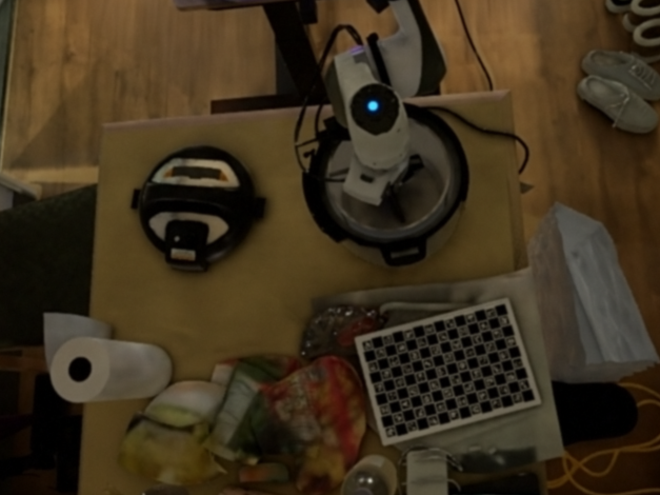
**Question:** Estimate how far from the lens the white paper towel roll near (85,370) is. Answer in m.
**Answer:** From the lens, the white paper towel roll near (85,370) is about 1.15 m away.

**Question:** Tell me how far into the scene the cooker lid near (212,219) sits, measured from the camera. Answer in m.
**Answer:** The camera is separated from the cooker lid near (212,219) by 1.36 m.

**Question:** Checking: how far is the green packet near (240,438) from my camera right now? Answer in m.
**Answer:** The camera's distance to the green packet near (240,438) comes out to 1.25 m.

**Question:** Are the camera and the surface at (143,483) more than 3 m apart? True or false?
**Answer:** false

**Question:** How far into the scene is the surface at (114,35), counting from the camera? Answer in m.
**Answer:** The surface at (114,35) sits 2.43 m from the camera.

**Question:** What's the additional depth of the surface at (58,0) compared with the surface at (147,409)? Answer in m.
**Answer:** The difference in camera distance, the surface at (58,0) minus the surface at (147,409), is 1.19 m.

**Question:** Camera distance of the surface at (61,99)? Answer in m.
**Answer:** The surface at (61,99) is at a depth of 2.41 m.

